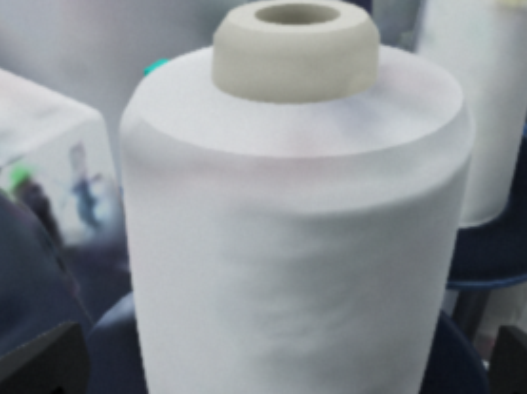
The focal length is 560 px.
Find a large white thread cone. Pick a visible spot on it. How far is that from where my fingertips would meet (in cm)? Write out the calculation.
Where the fingertips would meet: pixel (286, 353), depth ≈ 11.0 cm
Large white thread cone: pixel (280, 276), depth ≈ 7.7 cm
Forward = object depth - fingertip depth = 7.7 - 11.0 = -3.3 cm
Right of the fingertips ≈ 0.0 cm
Down from the fingertips ≈ -2.5 cm
Total distance = √(forward² + right² + down²) = √((-3.3)² + 0.0² + (-2.5)²) = 4.1 cm
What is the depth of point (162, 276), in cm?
8.8
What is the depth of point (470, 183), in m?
0.226
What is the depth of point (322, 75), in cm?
7.9
